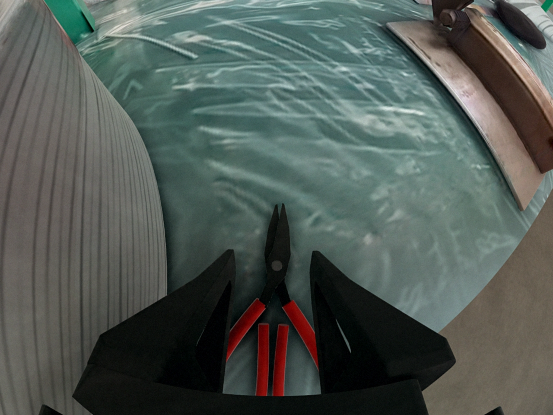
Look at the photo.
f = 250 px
In camera coordinates, the lever cutter at (523,102) has a depth of 0.138m.
Relative to the camera, the red handled snips at (280,263) sits at a depth of 0.124m.
Looking through the camera, the point at (377,253) is about 0.134m away.
